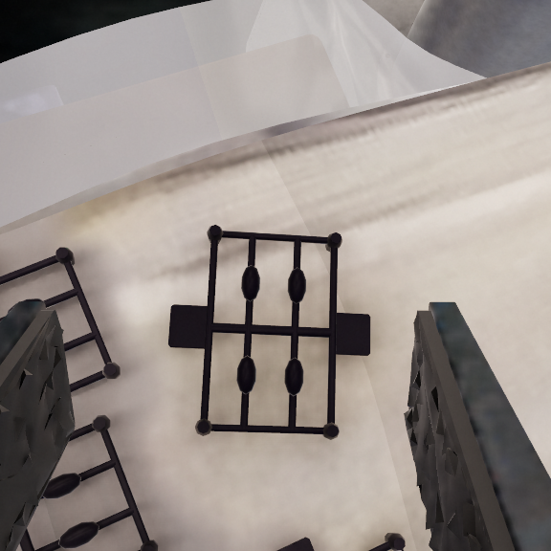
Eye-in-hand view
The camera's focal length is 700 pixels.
The spot at pixel x=211, y=273 or the spot at pixel x=272, y=168: which one is nearer the fingertips?
the spot at pixel x=211, y=273
Please give the horizontal and the vertical move that line up the jaws with the spot at pixel x=152, y=511. [inches]
left: 1.4 inches, then down: 3.5 inches
Give me the range from the camera to the spot at pixel x=152, y=511. [inches]
8.2 inches
